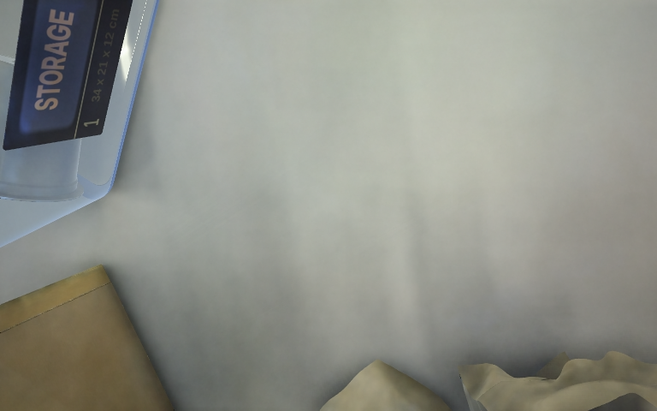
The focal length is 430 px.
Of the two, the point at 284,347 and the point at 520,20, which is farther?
the point at 284,347

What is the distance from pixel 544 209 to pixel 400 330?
64 millimetres

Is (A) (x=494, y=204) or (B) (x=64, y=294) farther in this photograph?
(B) (x=64, y=294)

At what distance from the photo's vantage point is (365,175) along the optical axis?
0.484 feet

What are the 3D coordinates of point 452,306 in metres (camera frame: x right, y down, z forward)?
(0.042, 0.034, 0.147)

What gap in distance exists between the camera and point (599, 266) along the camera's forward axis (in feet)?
0.419

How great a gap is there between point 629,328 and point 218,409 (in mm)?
166

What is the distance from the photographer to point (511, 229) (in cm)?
13.4

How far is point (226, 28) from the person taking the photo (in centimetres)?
15.4

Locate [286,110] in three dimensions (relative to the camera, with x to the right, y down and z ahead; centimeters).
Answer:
(-1.5, -3.4, 15.3)

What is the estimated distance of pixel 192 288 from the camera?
0.613 feet

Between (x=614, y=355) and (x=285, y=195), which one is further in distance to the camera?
(x=285, y=195)

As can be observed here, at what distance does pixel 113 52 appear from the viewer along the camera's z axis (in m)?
0.147

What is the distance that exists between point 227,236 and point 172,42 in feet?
0.255

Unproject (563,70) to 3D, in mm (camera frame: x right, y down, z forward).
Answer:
(66, -38, 120)

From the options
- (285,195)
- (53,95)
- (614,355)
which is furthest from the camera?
(285,195)

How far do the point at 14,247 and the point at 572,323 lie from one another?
0.258 metres

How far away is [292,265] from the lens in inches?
6.54

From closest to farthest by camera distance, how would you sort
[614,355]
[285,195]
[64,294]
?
[614,355] → [285,195] → [64,294]

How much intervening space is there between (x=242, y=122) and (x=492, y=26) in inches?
3.53

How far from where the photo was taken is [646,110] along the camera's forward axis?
11.5cm

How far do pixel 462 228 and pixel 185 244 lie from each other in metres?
0.114

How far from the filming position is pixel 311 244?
6.34 inches
